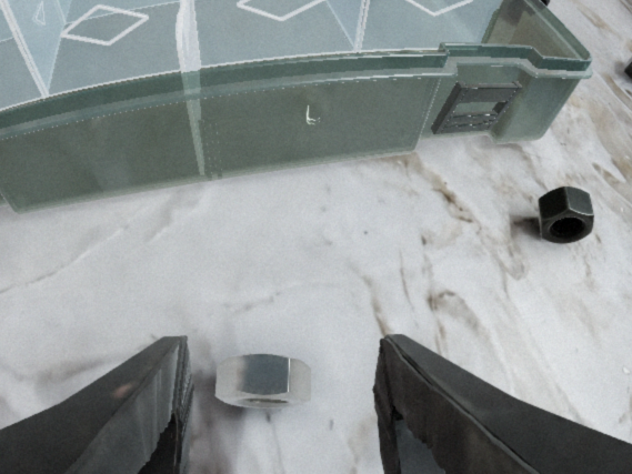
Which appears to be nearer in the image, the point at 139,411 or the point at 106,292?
the point at 139,411

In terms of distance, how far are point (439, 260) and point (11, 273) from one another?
149 millimetres

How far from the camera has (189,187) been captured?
0.153 meters

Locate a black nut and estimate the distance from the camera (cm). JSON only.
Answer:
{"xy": [574, 210], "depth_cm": 13.9}

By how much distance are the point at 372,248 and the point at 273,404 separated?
0.202 feet

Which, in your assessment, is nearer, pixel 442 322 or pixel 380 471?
pixel 380 471

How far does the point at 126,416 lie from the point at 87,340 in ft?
0.317

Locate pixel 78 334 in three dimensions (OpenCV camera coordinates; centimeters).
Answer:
(-7.3, 3.1, 12.1)

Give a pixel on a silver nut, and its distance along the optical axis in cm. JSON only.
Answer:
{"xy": [276, 383], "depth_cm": 10.1}

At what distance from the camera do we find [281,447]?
0.370ft

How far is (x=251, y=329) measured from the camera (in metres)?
0.129

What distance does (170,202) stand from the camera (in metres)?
0.149

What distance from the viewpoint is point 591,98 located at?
21.0 cm

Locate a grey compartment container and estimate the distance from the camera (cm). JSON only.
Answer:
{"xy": [51, 29], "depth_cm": 13.7}

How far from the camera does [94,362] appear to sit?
118 millimetres

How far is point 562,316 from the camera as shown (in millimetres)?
141

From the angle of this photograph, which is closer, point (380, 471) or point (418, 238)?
point (380, 471)

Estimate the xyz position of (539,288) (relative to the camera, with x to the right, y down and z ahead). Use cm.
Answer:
(8.1, 1.9, 14.6)

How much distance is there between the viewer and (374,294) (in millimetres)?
139
